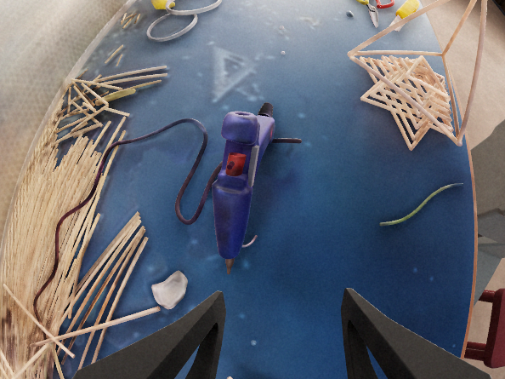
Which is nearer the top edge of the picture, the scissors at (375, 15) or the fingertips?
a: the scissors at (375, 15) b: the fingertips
a
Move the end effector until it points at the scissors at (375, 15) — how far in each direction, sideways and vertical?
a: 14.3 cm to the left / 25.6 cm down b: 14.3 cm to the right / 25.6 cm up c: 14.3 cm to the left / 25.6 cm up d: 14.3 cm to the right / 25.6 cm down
b
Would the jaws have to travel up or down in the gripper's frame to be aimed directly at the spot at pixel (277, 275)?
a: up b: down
b
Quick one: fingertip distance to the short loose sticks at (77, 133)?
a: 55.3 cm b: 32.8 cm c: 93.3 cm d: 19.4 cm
b
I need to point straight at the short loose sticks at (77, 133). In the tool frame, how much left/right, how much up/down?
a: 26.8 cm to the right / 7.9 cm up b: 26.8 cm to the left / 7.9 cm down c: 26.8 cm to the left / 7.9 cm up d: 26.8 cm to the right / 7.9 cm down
c
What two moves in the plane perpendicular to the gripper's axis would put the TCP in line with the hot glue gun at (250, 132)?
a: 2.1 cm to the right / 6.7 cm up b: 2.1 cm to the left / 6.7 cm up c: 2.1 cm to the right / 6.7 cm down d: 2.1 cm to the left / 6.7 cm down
b
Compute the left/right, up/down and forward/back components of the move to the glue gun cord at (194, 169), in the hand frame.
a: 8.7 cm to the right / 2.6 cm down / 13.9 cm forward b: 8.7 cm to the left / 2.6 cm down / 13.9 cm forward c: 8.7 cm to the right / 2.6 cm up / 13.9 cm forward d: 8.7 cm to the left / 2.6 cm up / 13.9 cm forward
d
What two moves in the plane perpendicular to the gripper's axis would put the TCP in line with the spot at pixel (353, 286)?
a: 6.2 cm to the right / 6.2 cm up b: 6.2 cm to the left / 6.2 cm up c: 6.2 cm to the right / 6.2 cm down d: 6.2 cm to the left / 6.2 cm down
c
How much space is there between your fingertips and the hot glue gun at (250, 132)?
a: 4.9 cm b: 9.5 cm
b
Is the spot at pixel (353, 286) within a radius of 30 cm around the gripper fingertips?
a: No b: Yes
b
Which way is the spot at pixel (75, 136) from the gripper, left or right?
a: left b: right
a
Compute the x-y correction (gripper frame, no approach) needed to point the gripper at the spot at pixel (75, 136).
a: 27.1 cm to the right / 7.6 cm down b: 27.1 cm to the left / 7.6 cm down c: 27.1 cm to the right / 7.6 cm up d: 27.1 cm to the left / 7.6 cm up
d
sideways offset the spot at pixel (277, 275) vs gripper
0.6 cm to the left
